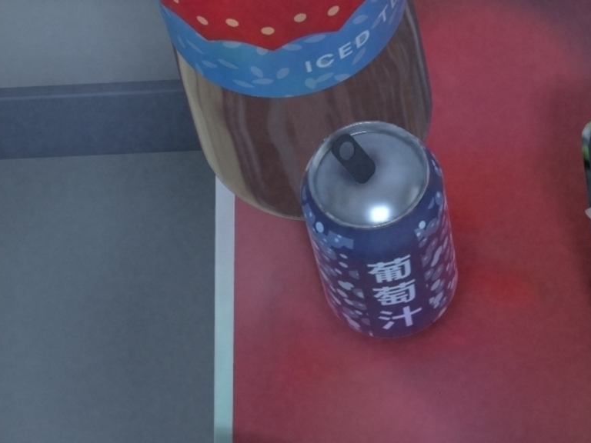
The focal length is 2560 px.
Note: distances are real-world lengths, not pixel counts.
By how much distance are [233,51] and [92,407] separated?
0.976m

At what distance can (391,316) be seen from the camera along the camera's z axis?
3.887 feet

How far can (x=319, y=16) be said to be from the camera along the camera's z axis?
1.073 m

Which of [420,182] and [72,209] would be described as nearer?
[420,182]

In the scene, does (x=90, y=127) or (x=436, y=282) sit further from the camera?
(x=90, y=127)

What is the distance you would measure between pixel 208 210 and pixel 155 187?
51mm

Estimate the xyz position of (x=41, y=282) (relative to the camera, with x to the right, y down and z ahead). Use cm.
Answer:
(-20.7, 5.0, 209.1)

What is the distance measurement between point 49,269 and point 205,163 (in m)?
0.155

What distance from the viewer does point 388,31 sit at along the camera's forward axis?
1.124 meters

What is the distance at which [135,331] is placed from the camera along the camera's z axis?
2060mm

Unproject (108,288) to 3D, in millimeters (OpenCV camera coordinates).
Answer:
(-152, 55, 2080)

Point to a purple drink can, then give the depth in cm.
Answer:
(378, 190), 112.8 cm

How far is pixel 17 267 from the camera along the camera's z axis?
2100mm

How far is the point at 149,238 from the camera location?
6.876 feet

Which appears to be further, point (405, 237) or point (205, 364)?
point (205, 364)

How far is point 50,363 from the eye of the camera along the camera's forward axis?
205.7 cm

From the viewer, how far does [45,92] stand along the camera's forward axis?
2054 millimetres

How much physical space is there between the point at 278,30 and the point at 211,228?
1023mm
